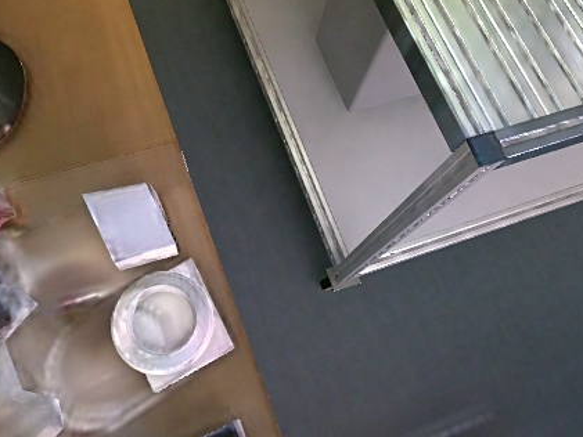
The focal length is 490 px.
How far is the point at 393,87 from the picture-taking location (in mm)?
1355

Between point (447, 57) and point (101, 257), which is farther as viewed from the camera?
point (447, 57)

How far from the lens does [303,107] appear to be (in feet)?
4.581

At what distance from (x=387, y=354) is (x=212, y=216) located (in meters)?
0.617

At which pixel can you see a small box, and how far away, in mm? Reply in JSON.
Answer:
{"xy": [121, 226], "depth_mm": 551}

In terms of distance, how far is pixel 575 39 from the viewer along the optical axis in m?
0.704

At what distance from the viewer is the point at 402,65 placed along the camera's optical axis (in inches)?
49.30

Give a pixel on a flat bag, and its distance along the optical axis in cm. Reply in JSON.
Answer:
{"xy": [6, 407], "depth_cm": 50.0}

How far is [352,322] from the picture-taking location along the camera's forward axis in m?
1.370

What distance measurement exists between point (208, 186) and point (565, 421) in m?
1.168

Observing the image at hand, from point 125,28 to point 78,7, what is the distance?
77 millimetres

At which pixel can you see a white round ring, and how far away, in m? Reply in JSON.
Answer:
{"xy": [168, 349], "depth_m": 0.540}

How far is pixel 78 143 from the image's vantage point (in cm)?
61.8

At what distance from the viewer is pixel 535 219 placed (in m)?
1.565

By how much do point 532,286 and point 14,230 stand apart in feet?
4.582

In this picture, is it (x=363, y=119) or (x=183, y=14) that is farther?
(x=183, y=14)

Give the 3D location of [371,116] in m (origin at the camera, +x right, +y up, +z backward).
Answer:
(0.228, 0.292, -1.419)

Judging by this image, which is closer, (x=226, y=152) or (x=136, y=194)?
(x=136, y=194)

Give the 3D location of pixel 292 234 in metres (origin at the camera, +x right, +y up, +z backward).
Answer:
(0.002, -0.046, -1.426)

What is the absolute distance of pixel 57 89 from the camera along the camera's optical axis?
2.094ft
